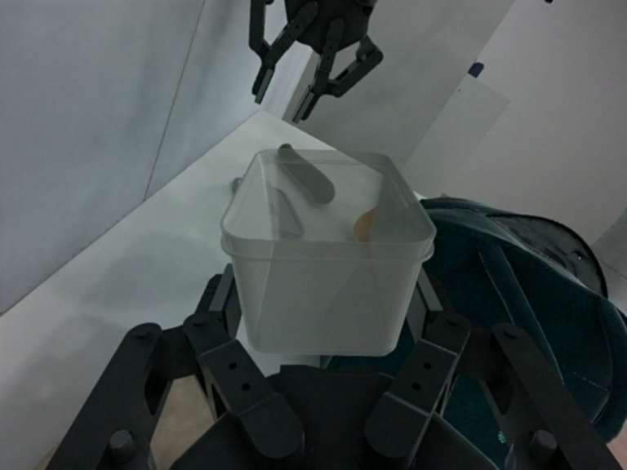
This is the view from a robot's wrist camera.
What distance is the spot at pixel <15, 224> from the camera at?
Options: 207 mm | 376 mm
207 mm
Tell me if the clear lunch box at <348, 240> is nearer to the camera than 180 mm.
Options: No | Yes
No
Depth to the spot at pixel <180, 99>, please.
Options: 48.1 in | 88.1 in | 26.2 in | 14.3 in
14.3 in
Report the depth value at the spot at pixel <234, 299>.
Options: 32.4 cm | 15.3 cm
15.3 cm
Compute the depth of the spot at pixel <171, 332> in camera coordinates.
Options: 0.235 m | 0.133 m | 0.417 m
0.133 m
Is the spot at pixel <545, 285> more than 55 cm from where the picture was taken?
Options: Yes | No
No
